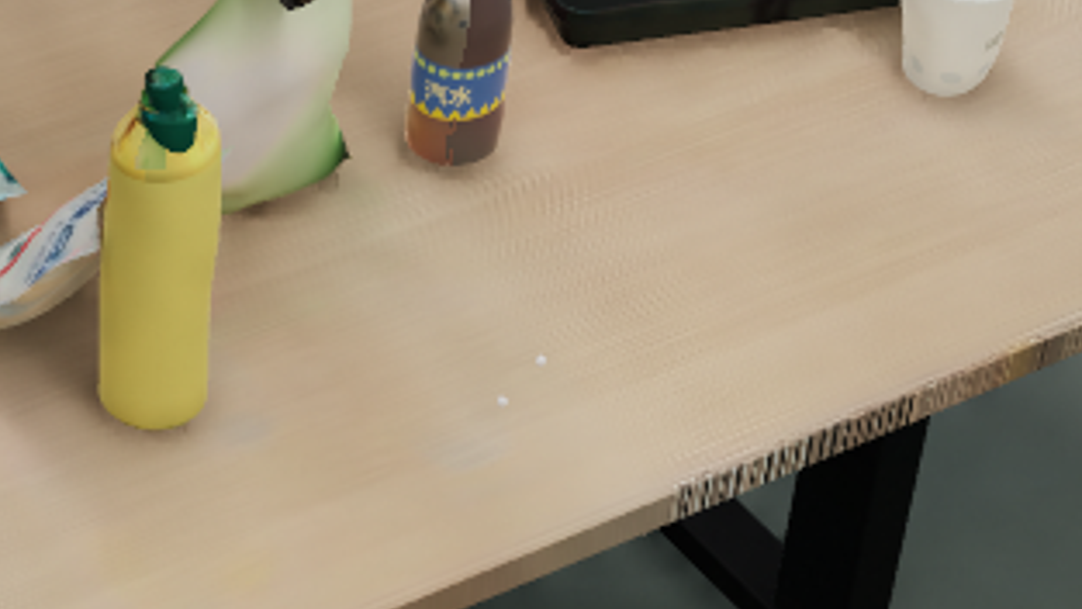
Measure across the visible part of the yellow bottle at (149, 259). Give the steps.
Physical size: about 6.2 cm
Opposite edges: (100, 256), (213, 265)
Size in the image = sqrt((213 - 100)^2 + (265 - 256)^2) = 113 px
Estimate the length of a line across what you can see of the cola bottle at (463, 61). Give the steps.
Physical size: about 5.8 cm
Opposite edges: (412, 55), (508, 67)
Size in the image = sqrt((508 - 412)^2 + (67 - 55)^2) = 97 px
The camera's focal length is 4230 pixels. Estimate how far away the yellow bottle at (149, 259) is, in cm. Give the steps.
Distance = focal length * physical size / size in the image = 4230 * 6.2 / 113 = 232.1 cm
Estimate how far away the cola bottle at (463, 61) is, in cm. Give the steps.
Distance = focal length * physical size / size in the image = 4230 * 5.8 / 97 = 252.9 cm
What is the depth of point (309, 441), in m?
2.401
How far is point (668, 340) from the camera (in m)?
2.488
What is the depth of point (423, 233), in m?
2.540
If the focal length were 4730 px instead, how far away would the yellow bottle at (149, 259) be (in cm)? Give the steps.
Distance = focal length * physical size / size in the image = 4730 * 6.2 / 113 = 259.5 cm
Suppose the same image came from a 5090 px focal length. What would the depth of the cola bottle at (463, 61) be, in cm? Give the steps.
Distance = focal length * physical size / size in the image = 5090 * 5.8 / 97 = 304.4 cm
